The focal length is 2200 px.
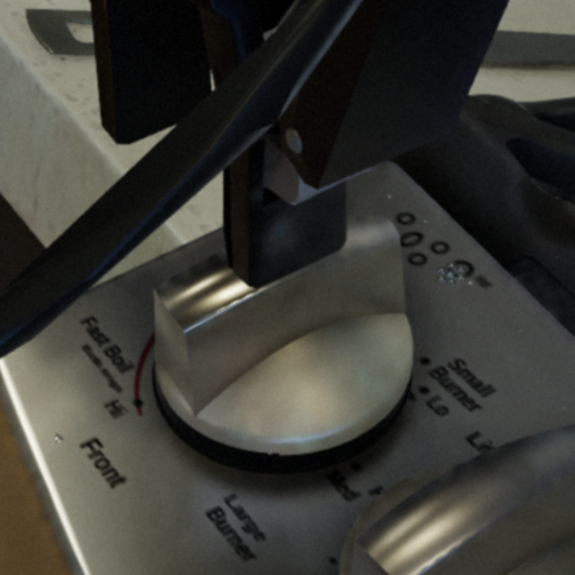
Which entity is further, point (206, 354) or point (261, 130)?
point (206, 354)

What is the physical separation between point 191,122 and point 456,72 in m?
0.150

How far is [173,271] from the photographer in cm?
48.1

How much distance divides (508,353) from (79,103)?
146 millimetres

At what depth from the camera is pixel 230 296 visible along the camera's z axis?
0.426 m

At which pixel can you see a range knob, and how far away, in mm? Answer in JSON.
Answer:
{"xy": [233, 348], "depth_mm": 431}

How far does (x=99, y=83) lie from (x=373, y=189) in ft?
0.319

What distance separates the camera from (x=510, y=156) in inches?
19.72

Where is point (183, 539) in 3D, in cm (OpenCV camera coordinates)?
(-2.0, 4.9, 43.0)

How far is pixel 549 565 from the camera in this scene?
40.1 cm

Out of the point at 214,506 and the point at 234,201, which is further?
the point at 214,506

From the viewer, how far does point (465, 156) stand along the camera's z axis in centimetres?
50.5

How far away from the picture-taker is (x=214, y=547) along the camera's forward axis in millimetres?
428

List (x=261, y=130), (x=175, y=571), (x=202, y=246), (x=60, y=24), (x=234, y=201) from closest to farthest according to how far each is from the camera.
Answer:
1. (x=261, y=130)
2. (x=234, y=201)
3. (x=175, y=571)
4. (x=202, y=246)
5. (x=60, y=24)

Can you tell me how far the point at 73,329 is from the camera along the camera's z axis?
47.0 cm

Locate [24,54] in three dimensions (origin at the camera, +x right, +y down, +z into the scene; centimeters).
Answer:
(-6.7, -6.0, 56.4)

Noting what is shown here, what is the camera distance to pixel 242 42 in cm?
35.2
